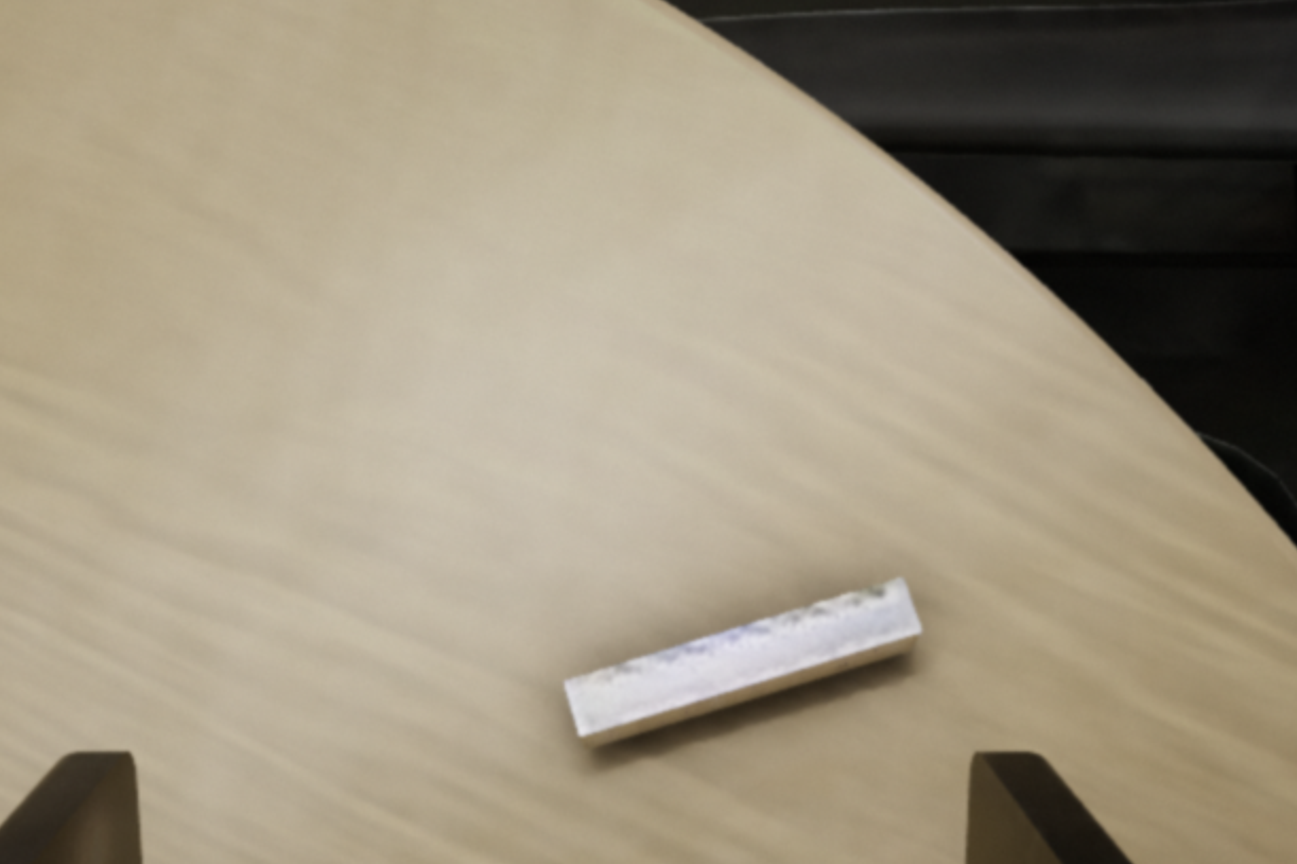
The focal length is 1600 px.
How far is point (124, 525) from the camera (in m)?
0.291
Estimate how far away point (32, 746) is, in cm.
28.3
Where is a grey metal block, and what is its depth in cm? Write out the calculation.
Pixel: (682, 669)
Opposite edges: (573, 715), (914, 611)
Size in pixels = √((914 − 573)² + (715 − 611)²) = 357 px
Actual size ≈ 5.8 cm
Distance from the camera = focal length × actual size / size in pixels = 1600 × 5.8 / 357 = 26.0 cm
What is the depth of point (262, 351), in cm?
29.6
